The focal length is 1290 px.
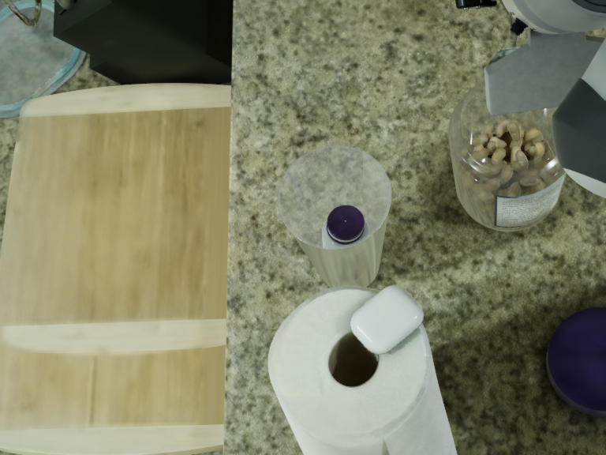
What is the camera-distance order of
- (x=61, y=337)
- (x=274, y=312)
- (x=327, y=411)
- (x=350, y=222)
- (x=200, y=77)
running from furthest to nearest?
(x=200, y=77) → (x=61, y=337) → (x=274, y=312) → (x=350, y=222) → (x=327, y=411)

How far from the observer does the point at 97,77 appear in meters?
1.706

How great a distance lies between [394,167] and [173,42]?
0.327 metres

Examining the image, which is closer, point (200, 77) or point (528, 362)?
point (528, 362)

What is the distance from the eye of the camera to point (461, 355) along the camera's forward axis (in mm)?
1376

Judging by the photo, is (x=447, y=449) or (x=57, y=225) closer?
(x=447, y=449)

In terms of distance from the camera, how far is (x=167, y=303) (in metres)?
1.541

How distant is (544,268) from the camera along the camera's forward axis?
4.606 feet

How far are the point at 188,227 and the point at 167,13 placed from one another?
264 mm

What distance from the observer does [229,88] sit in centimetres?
165.0

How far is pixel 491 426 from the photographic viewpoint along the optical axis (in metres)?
1.342

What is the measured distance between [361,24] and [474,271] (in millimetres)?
345

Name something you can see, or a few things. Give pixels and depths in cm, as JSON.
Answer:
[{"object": "small white case", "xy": [379, 330], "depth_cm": 108.4}]

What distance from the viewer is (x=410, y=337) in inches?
43.18

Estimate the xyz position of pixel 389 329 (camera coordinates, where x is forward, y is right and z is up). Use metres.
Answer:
(1.084, 0.073, -0.086)

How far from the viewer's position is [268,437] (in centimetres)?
136.4

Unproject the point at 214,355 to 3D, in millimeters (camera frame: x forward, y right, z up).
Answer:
(1508, -104, -150)

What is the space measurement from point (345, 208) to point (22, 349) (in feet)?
1.517
